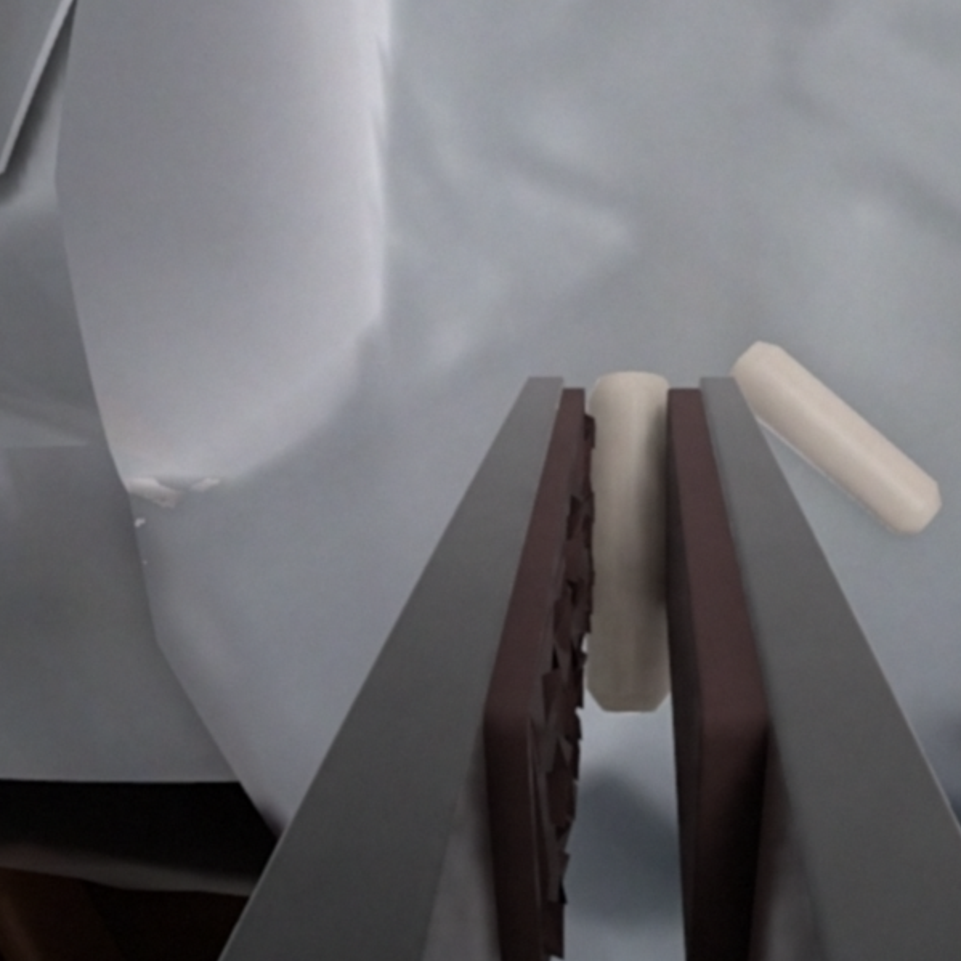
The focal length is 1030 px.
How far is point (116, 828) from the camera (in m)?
0.20
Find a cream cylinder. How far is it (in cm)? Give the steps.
Position in the image: (778, 400)
Opposite edges: (739, 358), (929, 521)
Size in the image = √((929 - 739)² + (521 - 358)²) = 250 px
True size ≈ 3.2 cm
Depth = focal length · true size / size in the image = 1030 · 3.2 / 250 = 13.2 cm
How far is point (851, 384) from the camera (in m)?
0.14
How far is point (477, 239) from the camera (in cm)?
14.3
